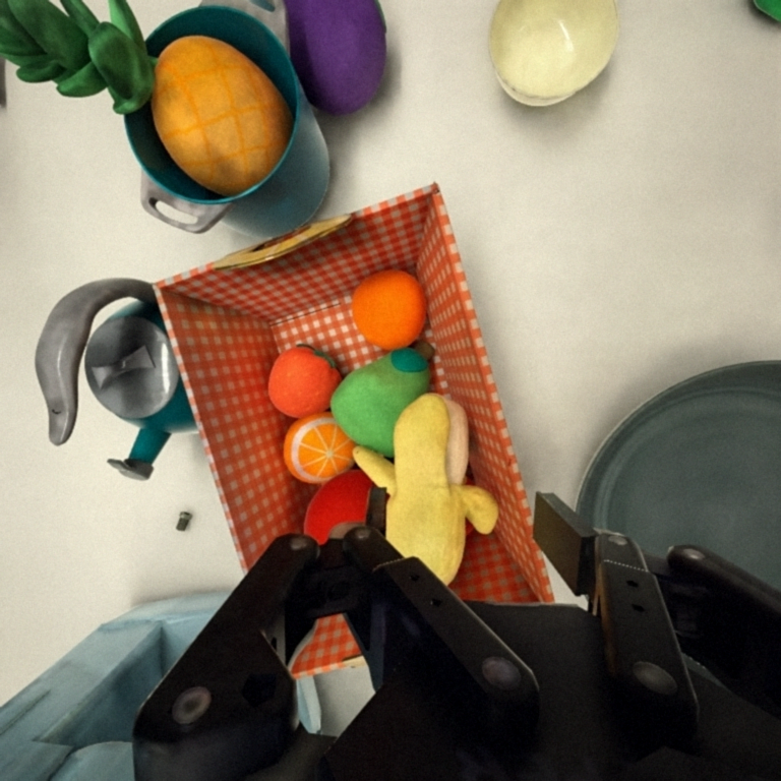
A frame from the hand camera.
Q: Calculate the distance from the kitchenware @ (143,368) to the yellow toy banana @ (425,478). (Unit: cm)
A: 20.3 cm or so.
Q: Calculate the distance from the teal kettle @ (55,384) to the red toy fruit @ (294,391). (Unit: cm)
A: 13.0 cm or so.
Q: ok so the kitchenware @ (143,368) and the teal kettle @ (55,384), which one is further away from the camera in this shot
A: The kitchenware lies farther out.
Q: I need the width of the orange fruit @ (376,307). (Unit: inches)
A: Something like 2.1 in.
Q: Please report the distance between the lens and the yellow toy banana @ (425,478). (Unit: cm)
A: Close to 20.2 cm.
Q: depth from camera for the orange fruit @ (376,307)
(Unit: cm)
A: 25.0 cm, roughly.
